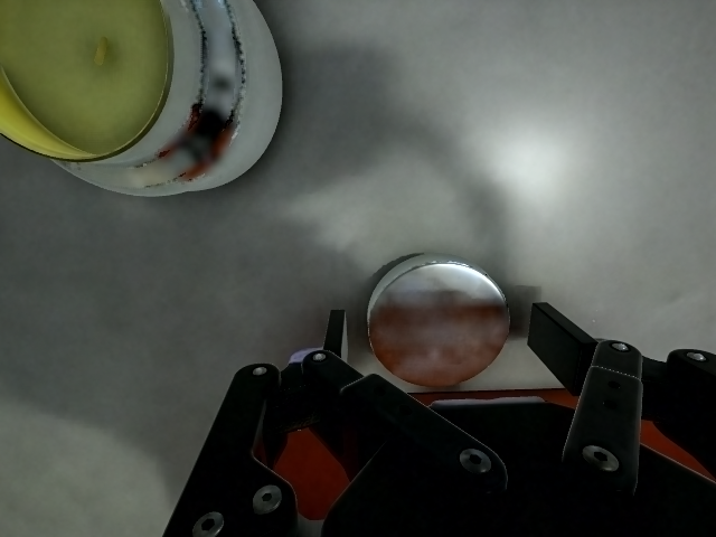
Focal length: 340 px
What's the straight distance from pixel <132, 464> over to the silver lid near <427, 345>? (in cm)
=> 18.8
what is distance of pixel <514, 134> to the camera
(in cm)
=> 14.1
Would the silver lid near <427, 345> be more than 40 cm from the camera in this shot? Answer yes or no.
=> no
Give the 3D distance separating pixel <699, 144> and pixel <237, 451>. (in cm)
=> 20.0
